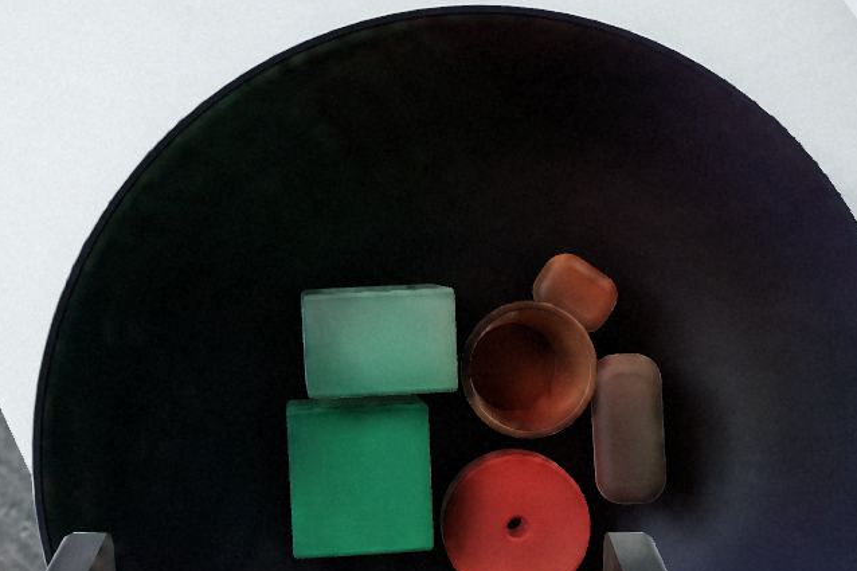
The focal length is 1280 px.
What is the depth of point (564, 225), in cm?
30.2
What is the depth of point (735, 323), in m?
0.292
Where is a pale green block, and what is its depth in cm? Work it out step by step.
Pixel: (414, 321)
Edge pixels: (303, 344), (456, 337)
Size in the image = sqrt((456 - 303)**2 + (344 - 337)**2) = 153 px
Actual size ~ 3.3 cm
Depth = focal length * actual size / size in the image = 1280 * 3.3 / 153 = 27.6 cm
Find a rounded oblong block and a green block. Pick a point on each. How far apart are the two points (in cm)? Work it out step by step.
Rounded oblong block: pixel (627, 414), depth ~ 28.4 cm
Green block: pixel (337, 476), depth ~ 28.1 cm
Gap in the image plane ~ 6.6 cm
Depth gap = 28.4 - 28.1 = 0.3 cm
Distance = sqrt(gap in the image plane**2 + depth gap**2) = sqrt(6.6**2 + 0.3**2) = 6.6 cm
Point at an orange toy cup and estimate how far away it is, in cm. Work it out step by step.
Pixel: (525, 370)
Edge pixels: (490, 426), (596, 268)
Size in the image = sqrt((596 - 490)**2 + (426 - 268)**2) = 190 px
Actual size ~ 4.2 cm
Depth = focal length * actual size / size in the image = 1280 * 4.2 / 190 = 28.3 cm
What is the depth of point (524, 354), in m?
0.304
